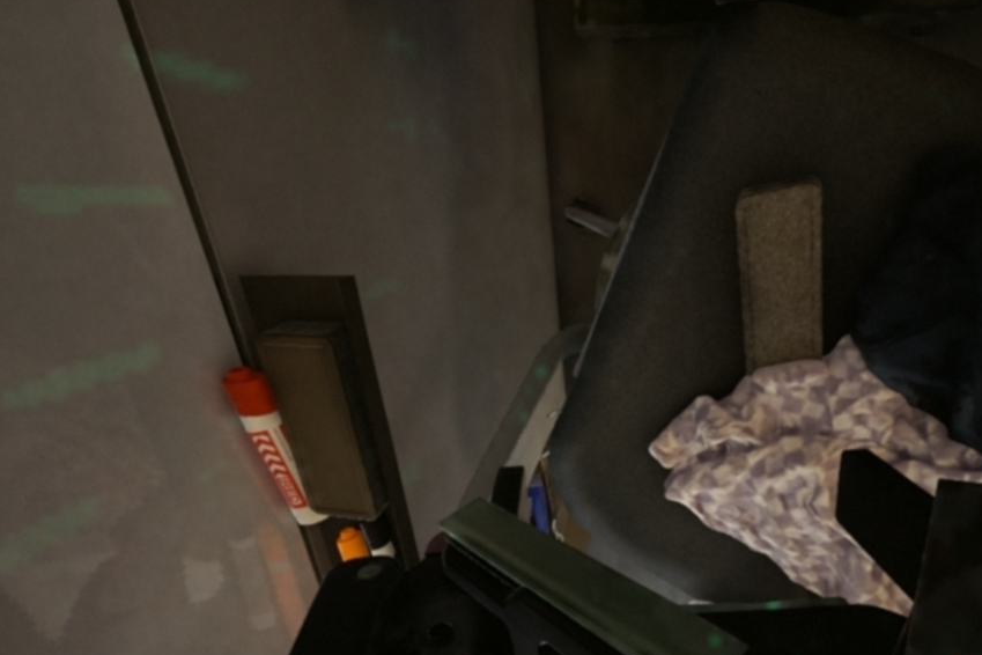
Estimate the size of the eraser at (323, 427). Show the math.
True span ≈ 12.9 cm
Endpoints: (297, 320), (346, 517)
Apparent span = √((346 − 297)² + (517 − 320)²) = 203 px
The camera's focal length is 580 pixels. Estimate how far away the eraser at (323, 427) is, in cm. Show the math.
Distance = focal length × true span ÷ apparent span = 580 × 12.9 ÷ 203 = 36.9 cm
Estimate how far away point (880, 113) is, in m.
0.38
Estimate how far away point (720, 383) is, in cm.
47.9
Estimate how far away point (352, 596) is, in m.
0.10
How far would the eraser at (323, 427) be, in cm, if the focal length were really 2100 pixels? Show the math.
Distance = focal length × true span ÷ apparent span = 2100 × 12.9 ÷ 203 = 133.4 cm
